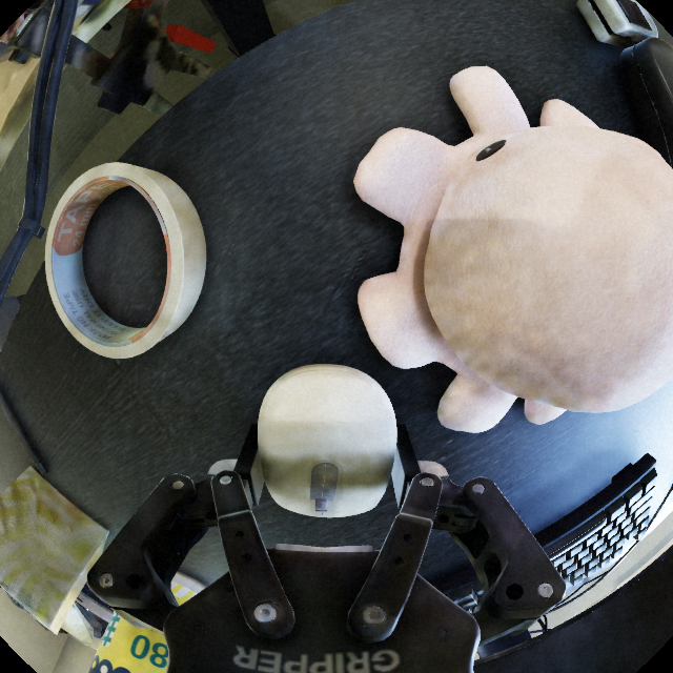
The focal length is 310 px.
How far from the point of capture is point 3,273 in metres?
0.064

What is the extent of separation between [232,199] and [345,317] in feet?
0.252

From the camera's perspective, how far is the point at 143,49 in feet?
0.437

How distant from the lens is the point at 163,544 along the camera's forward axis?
7.8 cm

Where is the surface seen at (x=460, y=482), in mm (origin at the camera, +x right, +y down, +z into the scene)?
(84, 98, 183)

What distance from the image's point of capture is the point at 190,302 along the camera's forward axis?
0.132 metres

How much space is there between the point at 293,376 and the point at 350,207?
0.077 m

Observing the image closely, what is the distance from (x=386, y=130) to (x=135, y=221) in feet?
0.429

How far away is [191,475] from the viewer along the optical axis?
0.590ft

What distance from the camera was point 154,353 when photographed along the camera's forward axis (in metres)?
0.152

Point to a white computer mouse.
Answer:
[325,469]

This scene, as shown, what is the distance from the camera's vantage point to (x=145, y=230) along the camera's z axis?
0.428ft

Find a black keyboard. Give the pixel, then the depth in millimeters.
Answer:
(577,555), 183 millimeters

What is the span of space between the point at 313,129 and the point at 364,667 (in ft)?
0.609

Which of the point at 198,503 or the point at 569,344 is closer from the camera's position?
the point at 569,344

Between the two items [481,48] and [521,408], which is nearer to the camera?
[481,48]

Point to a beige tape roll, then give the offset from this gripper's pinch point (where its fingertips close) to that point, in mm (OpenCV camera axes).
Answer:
(110,343), offset (-105, -47, -30)

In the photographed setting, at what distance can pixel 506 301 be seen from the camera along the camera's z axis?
0.231ft

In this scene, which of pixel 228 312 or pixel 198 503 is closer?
pixel 198 503

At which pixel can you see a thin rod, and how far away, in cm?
(19,434), 17.0 cm

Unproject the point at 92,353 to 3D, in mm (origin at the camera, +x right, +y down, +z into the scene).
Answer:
(-152, 11, 152)
